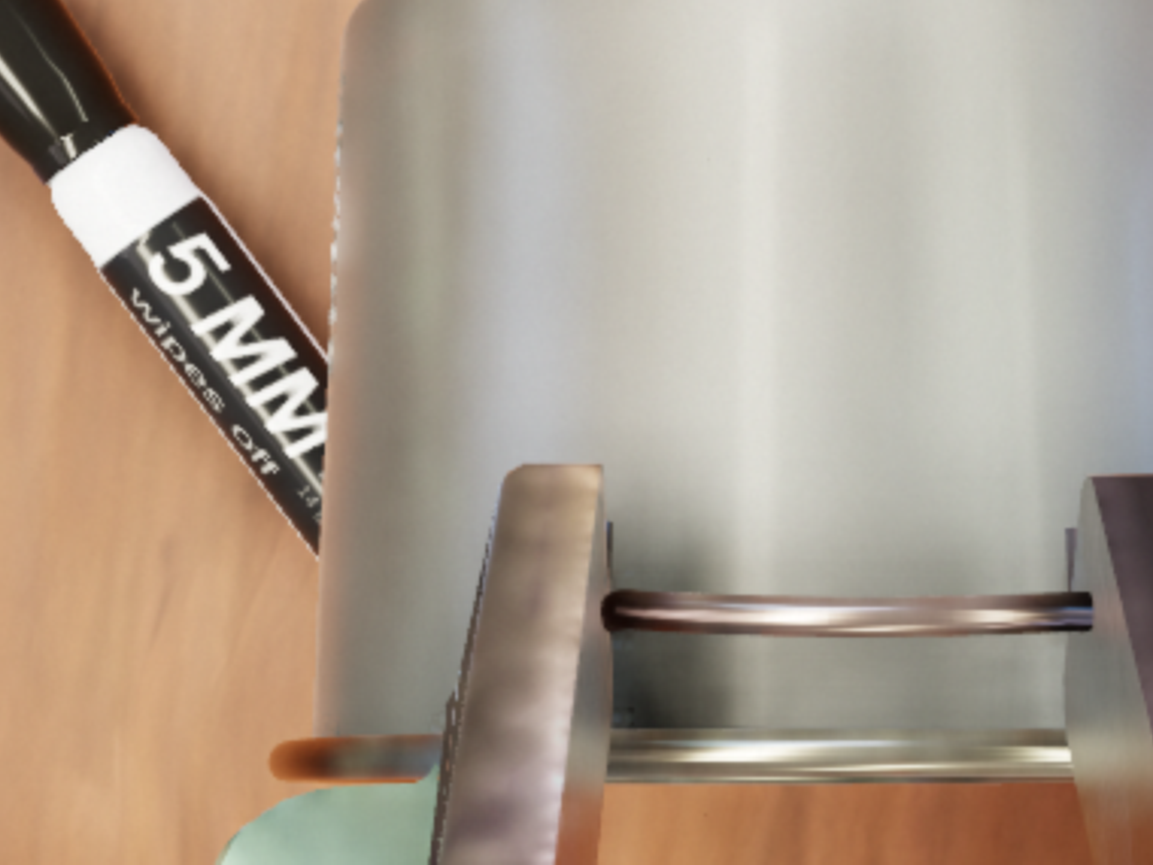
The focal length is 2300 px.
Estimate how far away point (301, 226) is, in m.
0.320
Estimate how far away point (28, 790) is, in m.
0.327
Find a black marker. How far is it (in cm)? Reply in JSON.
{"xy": [280, 390], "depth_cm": 30.5}
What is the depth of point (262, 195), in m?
0.320
